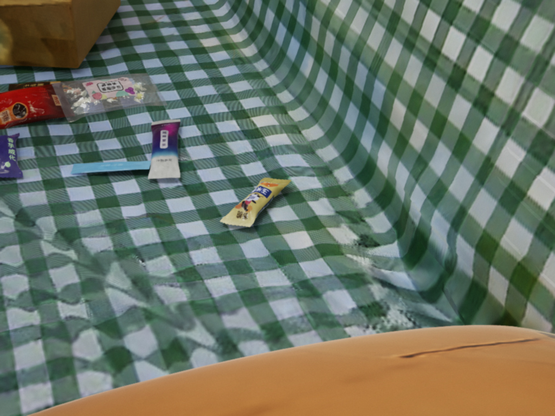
**Find the distance between the spot at (x=175, y=134) and the camera.**
Approximately 1.271 metres.

**Tell me how far it is between the light blue stick sachet at (x=145, y=166) and the spot at (x=446, y=396).**
Approximately 0.694 metres.

**camera to the light blue stick sachet at (x=145, y=166) distance pls**
Approximately 1.206 metres.

**Of the two, the yellow wrapped snack at (x=249, y=210) and the spot at (x=218, y=392), which is closest to the camera?**
The spot at (x=218, y=392).

**I need to know: is the spot at (x=478, y=344) nearer the camera than the large red drink packet at (x=47, y=107) is?**
Yes.

**Is it more than 0.5 metres from the camera to the spot at (x=446, y=396)?**
Yes.

**The spot at (x=4, y=60) vs the spot at (x=413, y=338): is the first one nearer the camera?**
No.

**i need the depth for the spot at (x=389, y=367)**
Approximately 0.645 metres.

